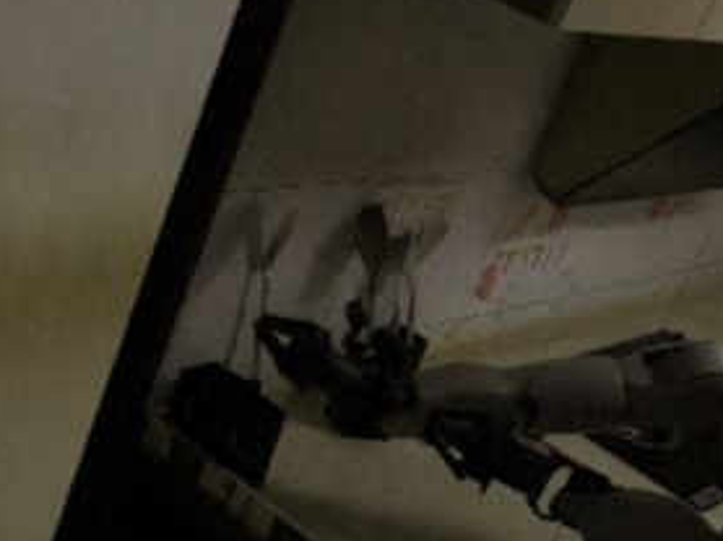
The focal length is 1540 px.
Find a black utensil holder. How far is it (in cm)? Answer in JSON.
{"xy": [271, 433], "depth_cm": 208.7}
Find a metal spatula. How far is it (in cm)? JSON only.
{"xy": [370, 232], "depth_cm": 226.6}
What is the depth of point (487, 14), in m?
2.27
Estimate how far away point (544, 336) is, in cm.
306.4
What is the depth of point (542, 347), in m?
3.03
